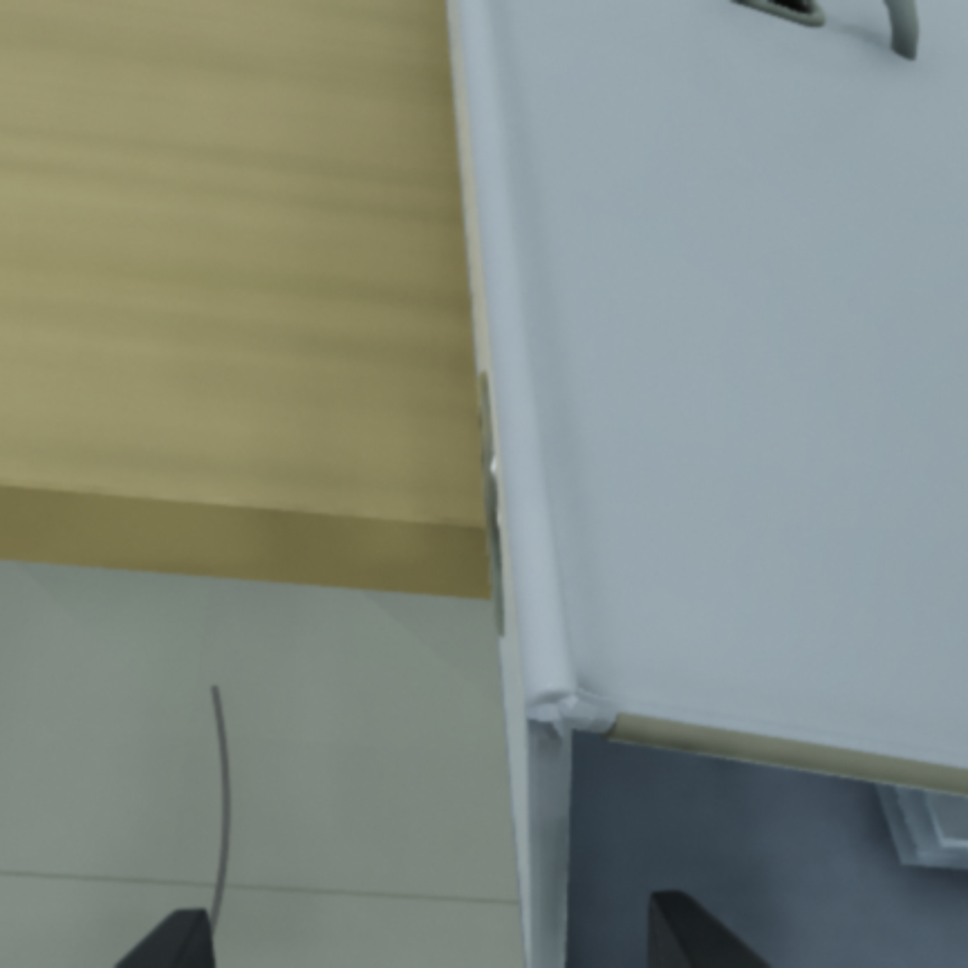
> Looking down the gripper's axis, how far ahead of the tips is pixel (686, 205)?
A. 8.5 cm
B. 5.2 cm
B. 5.2 cm
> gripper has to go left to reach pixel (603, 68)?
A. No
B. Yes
A. No
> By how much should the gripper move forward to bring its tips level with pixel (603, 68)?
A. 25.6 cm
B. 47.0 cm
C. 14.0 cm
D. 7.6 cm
D. 7.6 cm
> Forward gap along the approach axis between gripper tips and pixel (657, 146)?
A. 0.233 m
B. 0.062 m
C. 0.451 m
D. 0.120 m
B. 0.062 m
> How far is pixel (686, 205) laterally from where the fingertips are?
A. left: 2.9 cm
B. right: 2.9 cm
B. right: 2.9 cm
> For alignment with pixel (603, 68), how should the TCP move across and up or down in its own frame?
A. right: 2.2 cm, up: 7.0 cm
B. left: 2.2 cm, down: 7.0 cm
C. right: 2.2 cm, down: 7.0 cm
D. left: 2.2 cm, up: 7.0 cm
A. right: 2.2 cm, up: 7.0 cm
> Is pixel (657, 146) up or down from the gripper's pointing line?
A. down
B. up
B. up
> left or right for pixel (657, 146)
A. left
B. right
B. right
